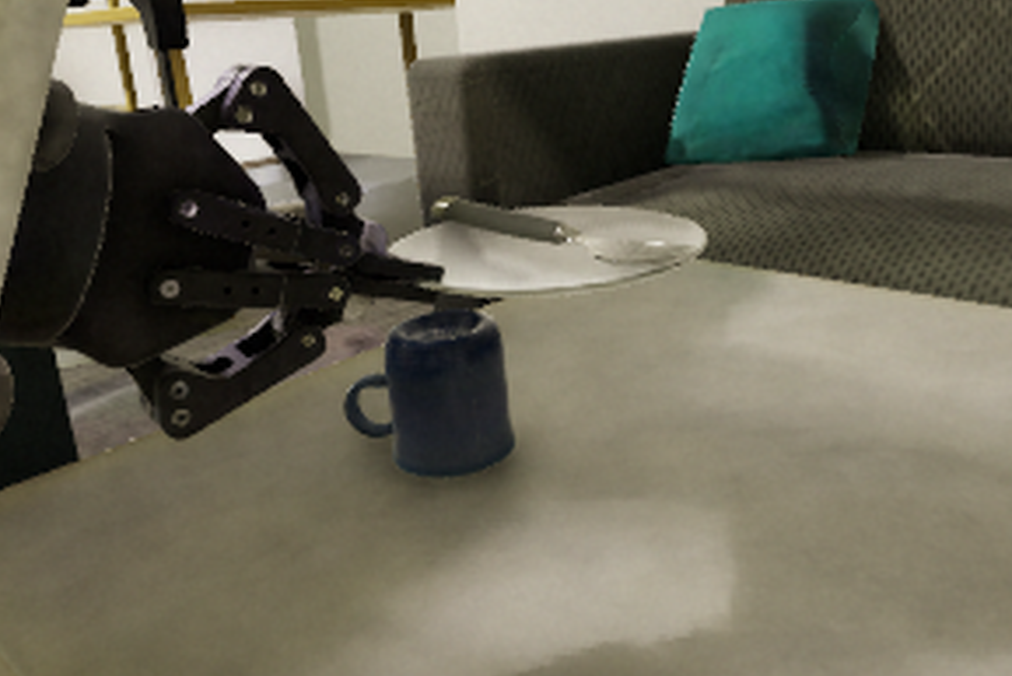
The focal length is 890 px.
Before I pick it up, is the teal cushion wider than 50 cm?
no
From the camera, how far is the spoon in cm? Leave out the unit.
40.5
Let me know the depth of the blue mug. [cm] Leave out the unit.
42.3
